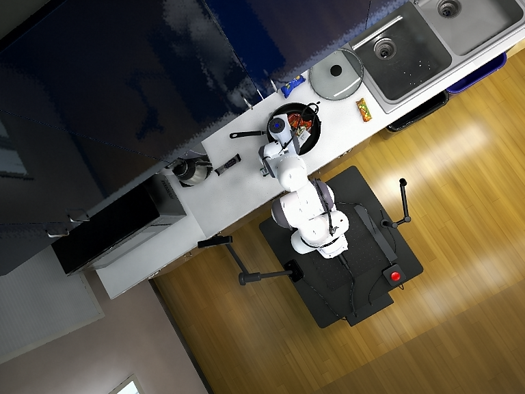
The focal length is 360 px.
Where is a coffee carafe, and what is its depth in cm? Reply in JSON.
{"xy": [193, 171], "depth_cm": 183.1}
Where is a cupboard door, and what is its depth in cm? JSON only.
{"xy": [74, 165], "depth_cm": 102.7}
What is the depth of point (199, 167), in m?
1.880
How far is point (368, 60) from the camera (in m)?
1.967
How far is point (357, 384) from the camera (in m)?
2.601
